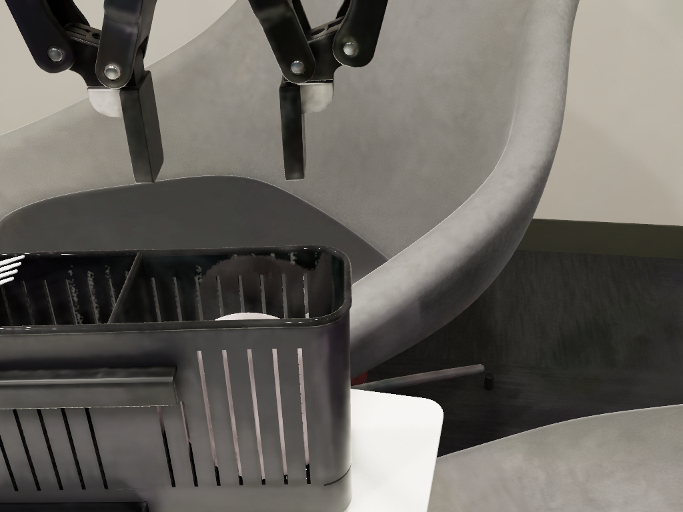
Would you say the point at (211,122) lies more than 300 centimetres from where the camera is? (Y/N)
N
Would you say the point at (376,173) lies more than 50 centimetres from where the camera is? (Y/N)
Y
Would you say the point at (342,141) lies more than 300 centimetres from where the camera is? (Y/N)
N
